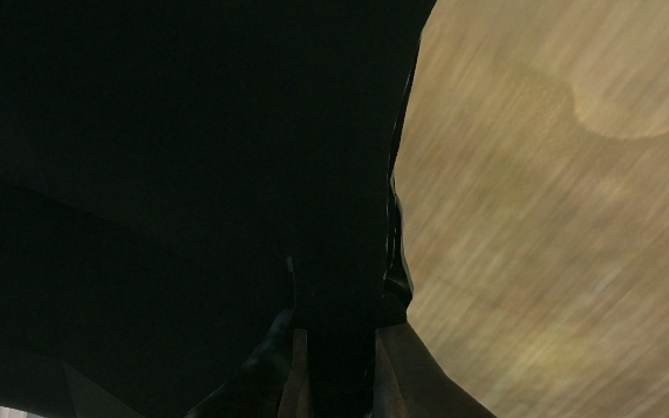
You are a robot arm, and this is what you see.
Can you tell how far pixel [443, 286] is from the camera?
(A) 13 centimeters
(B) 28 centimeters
B

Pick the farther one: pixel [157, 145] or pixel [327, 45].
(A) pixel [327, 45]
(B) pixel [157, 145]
B

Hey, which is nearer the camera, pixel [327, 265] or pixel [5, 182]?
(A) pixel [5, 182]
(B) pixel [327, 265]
B

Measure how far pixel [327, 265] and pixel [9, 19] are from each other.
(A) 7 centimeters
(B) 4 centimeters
A

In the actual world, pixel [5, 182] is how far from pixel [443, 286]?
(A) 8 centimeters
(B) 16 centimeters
B

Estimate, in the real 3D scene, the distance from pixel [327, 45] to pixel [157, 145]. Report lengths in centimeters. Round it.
4 centimeters.

